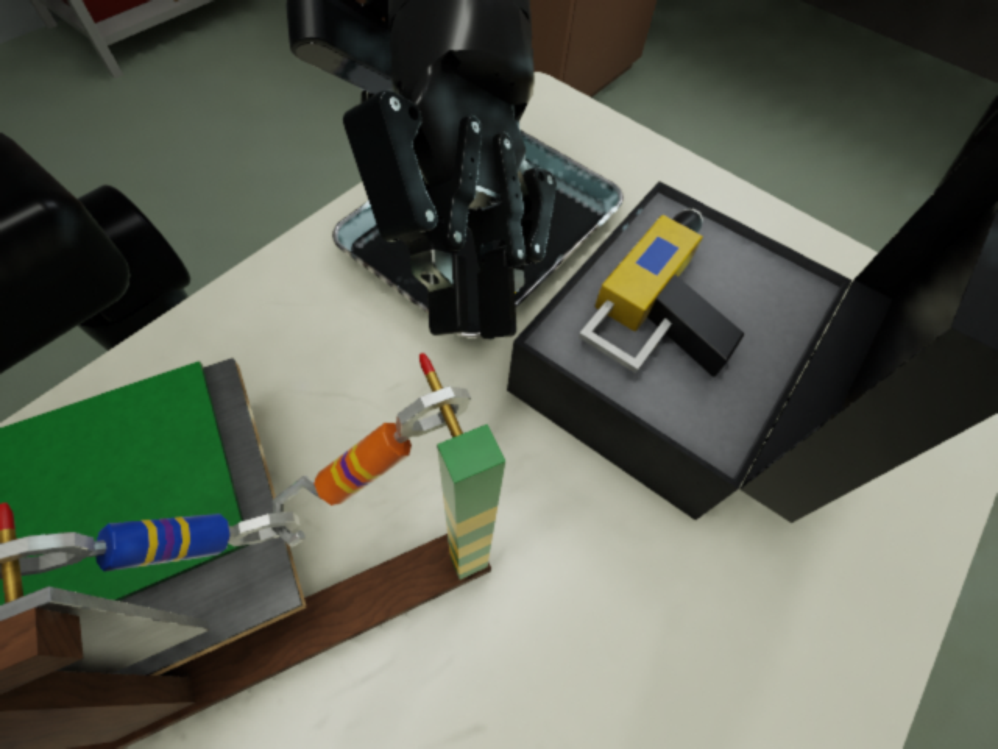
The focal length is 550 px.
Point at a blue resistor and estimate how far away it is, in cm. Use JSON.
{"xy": [184, 534], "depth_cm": 21.9}
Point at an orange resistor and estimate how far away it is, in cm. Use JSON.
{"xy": [385, 454], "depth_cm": 22.1}
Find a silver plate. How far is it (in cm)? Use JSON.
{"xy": [153, 631], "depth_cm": 23.2}
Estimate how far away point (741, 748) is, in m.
0.328
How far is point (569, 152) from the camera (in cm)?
58.8
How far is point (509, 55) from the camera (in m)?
0.261
